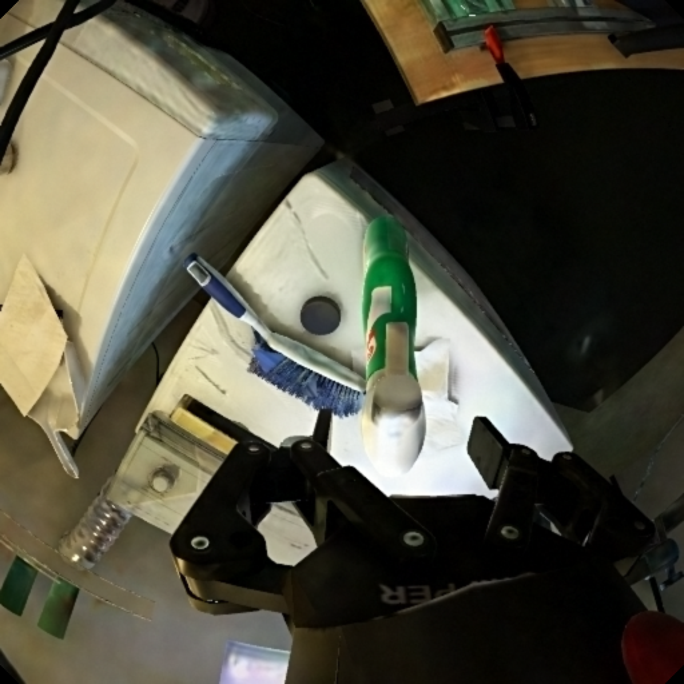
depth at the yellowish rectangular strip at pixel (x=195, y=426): 52.2 cm
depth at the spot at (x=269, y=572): 6.3 cm
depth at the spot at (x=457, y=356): 43.8 cm
